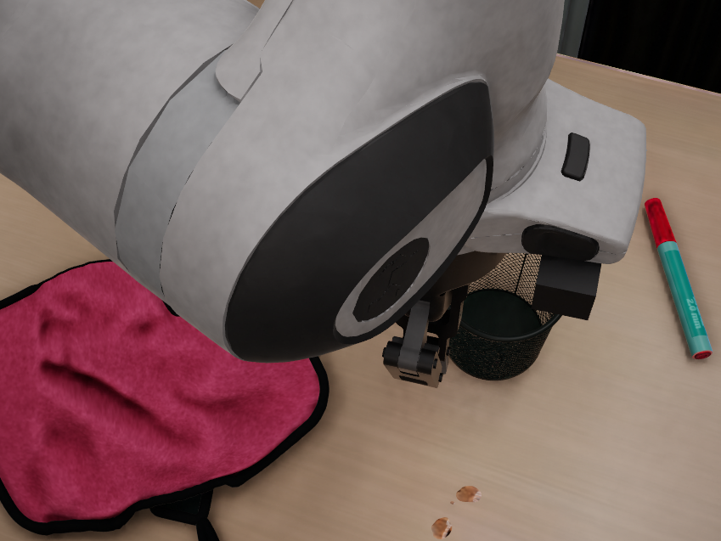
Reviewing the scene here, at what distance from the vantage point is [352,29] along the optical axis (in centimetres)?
24.5

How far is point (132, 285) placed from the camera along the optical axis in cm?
75.6

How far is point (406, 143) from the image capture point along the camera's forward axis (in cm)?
25.6

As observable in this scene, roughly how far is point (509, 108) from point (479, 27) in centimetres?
4.9

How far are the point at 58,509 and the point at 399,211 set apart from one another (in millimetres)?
509

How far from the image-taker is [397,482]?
67.7cm

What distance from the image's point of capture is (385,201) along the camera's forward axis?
252mm

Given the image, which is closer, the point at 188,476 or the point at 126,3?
the point at 126,3

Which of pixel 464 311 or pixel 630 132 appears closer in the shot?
pixel 630 132

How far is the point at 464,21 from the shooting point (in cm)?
25.6

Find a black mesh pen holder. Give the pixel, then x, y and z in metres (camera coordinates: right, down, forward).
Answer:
(505, 334), at (0.115, 0.050, 0.727)

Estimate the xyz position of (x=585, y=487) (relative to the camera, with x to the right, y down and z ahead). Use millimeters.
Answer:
(163, 157, 666)

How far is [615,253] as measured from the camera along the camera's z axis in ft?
1.207

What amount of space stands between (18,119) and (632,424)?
0.535 metres

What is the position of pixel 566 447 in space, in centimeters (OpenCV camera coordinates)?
(15.3, 13.1, 68.1)

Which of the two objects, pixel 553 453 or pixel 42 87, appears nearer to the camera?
pixel 42 87

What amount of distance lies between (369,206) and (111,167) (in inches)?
2.96

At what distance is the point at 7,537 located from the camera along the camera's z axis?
0.677 m
